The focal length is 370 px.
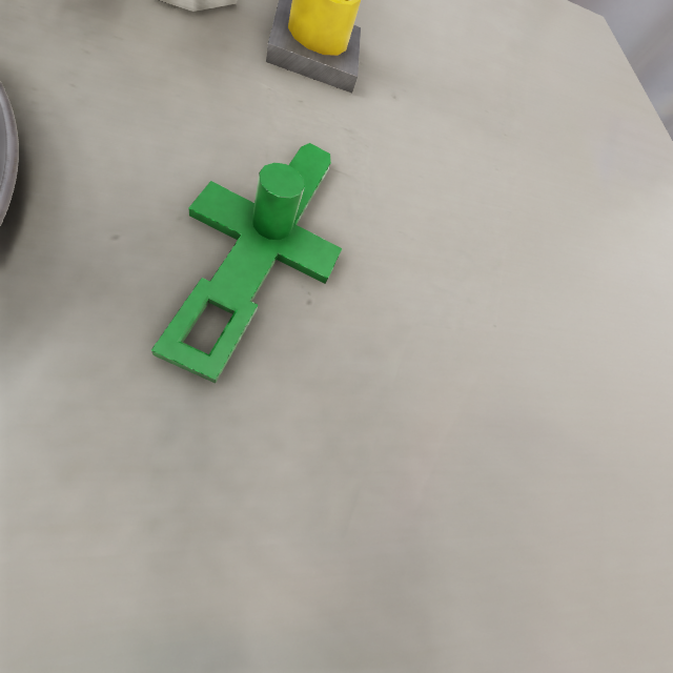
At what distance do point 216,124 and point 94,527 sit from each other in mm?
209

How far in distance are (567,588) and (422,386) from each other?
0.110 meters

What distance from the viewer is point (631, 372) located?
0.777 feet

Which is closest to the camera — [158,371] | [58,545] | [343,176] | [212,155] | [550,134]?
[58,545]

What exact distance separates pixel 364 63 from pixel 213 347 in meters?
0.261

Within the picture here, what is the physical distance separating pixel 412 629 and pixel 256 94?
294 mm

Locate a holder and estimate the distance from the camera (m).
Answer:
(297, 25), 0.242 m

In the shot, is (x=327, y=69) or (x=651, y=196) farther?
(x=651, y=196)

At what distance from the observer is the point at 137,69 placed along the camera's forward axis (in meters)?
0.212

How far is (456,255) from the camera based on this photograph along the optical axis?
0.231 m

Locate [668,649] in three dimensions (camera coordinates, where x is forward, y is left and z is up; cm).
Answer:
(17.0, -15.4, -14.5)

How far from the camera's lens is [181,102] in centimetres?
21.3

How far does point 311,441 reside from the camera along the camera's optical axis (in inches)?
6.26

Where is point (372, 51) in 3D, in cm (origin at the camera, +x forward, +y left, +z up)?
(29.5, -2.9, 22.9)

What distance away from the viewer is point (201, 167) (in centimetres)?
19.9

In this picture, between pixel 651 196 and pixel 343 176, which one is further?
pixel 651 196

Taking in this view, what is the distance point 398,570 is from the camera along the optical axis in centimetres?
14.9

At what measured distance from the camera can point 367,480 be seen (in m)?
0.160
